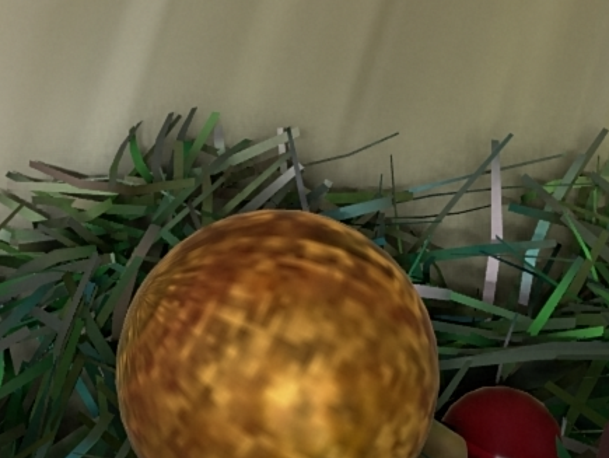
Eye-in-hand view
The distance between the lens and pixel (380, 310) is 0.14m.
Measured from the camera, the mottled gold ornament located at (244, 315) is 0.14m away.
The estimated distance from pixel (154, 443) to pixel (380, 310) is 0.03m.
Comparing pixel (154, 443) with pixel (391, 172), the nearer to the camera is pixel (154, 443).
